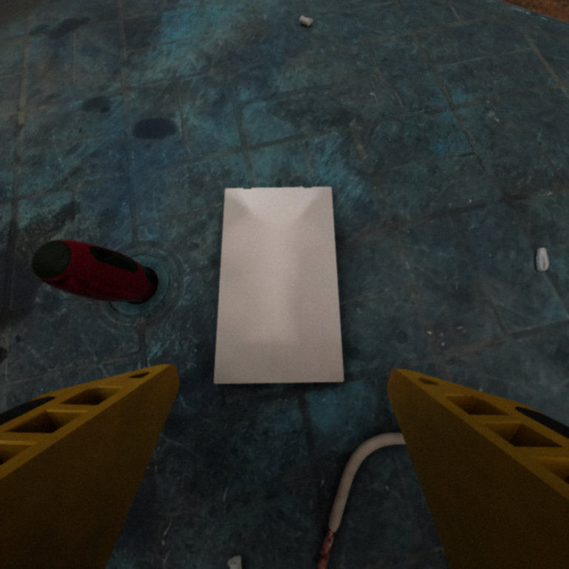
From the tips of the fingers, how far forward along the approach axis is the switch plate at (273,291)?

Approximately 42 mm

What's the forward offset of point (138,306) from the fingertips along the tool axis?

Approximately 51 mm

Teleop check: in the wrist view, should I jog up or down to line up with the switch plate at (273,291), and how far?

Up: 22 mm

How far is it, along the gripper's heading, from the fingertips to point (478,201)?

Approximately 94 mm

Guess how far point (307,26) is from the lens.

Approximately 192 mm

Which horizontal and vertical shift centers the end effector on point (307,26)?

Right: 20 mm; up: 222 mm

